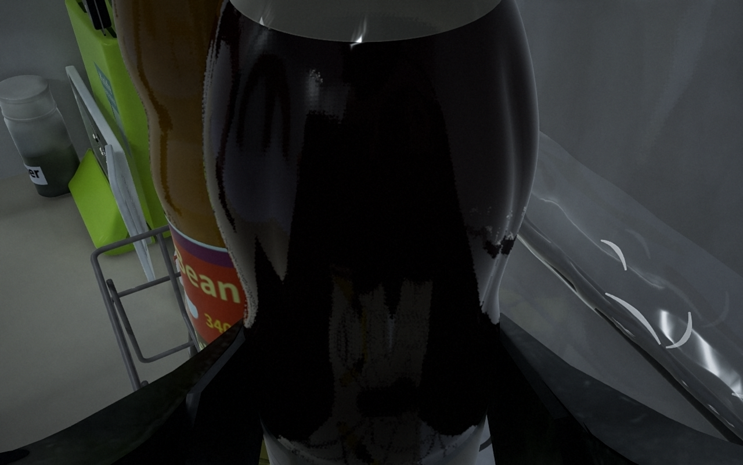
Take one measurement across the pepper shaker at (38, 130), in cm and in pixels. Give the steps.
True size ≈ 13.0 cm
Edges: (16, 76), (64, 194)
Size in the image = √((64 - 16)² + (194 - 76)²) = 127 px
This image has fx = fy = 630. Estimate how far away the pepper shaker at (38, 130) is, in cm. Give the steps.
Distance from the camera = focal length · true size / size in the image = 630 · 13.0 / 127 = 64.5 cm
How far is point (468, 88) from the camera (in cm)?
7.2
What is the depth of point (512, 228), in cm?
9.4
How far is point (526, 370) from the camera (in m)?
0.10
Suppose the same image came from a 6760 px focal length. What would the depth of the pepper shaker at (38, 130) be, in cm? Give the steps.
Distance from the camera = focal length · true size / size in the image = 6760 · 13.0 / 127 = 692.0 cm
